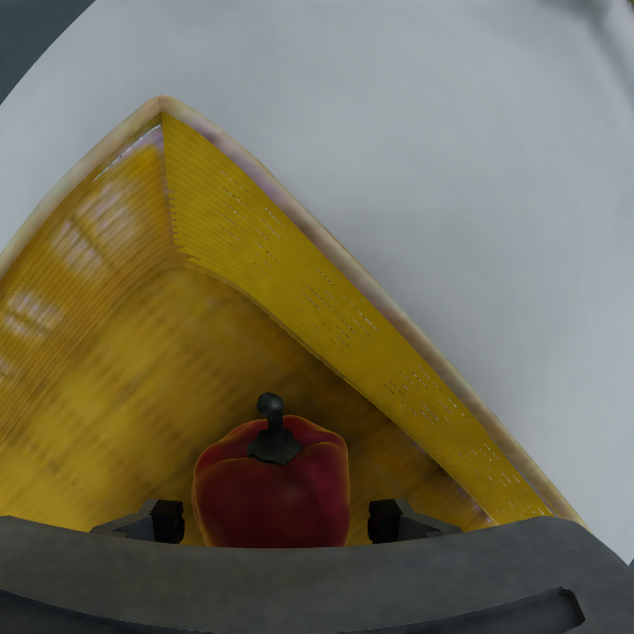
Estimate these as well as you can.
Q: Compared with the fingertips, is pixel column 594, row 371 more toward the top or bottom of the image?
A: Pixel column 594, row 371 is nearer the top of the image than the fingertips.
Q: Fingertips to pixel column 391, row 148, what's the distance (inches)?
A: 8 in, roughly.
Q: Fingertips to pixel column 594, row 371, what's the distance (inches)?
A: 9 in, roughly.
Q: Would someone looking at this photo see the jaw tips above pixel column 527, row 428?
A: No.
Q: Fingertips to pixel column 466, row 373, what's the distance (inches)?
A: 5 in, roughly.
